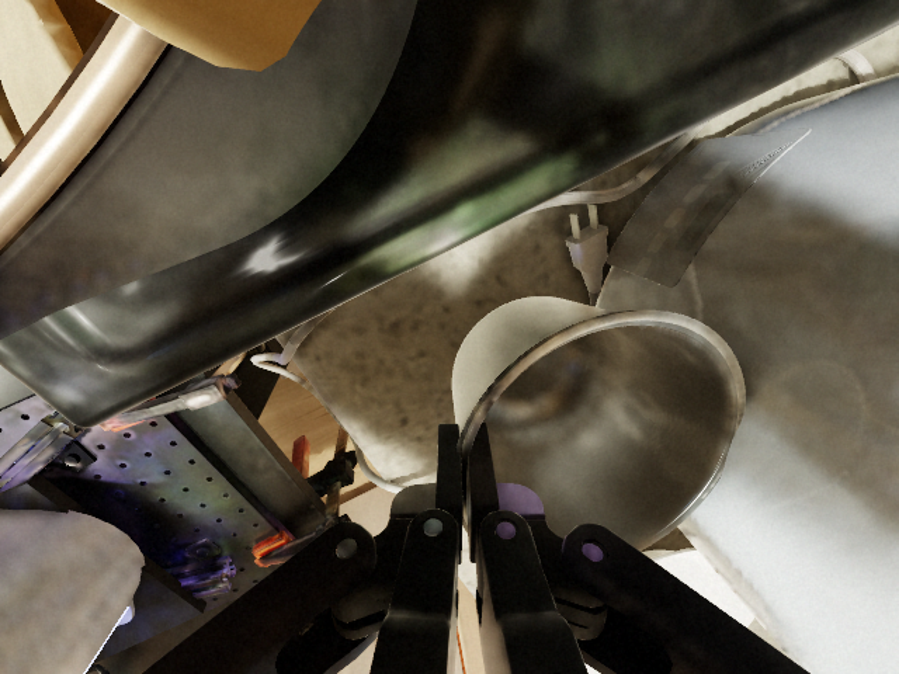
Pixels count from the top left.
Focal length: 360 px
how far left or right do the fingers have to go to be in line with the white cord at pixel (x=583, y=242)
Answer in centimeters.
7.1cm right
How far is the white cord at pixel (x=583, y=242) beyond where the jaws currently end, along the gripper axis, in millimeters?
106mm
